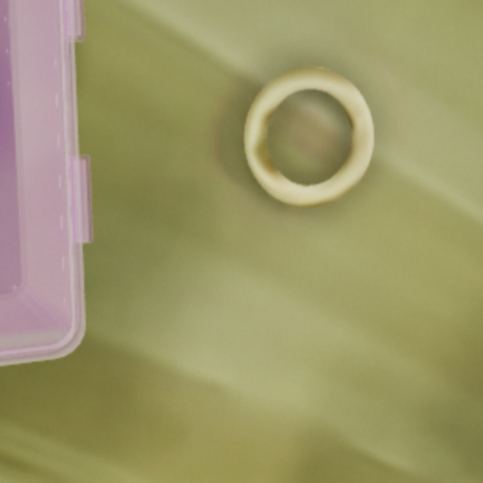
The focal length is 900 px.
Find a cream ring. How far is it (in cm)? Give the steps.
Pixel: (331, 193)
Endpoints: (309, 65), (309, 206)
Size in the image = 206 - 65 = 141 px
Physical size ~ 3.9 cm
Distance = focal length * physical size / size in the image = 900 * 3.9 / 141 = 24.9 cm
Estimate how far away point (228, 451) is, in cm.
25.2
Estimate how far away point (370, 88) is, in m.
0.26
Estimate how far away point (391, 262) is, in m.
0.27
